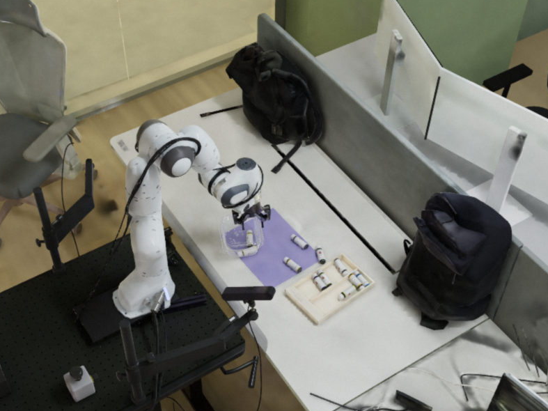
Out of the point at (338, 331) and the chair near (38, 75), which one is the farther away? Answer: the chair near (38, 75)
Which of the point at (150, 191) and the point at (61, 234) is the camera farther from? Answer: the point at (61, 234)
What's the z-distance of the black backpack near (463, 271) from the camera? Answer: 270 cm
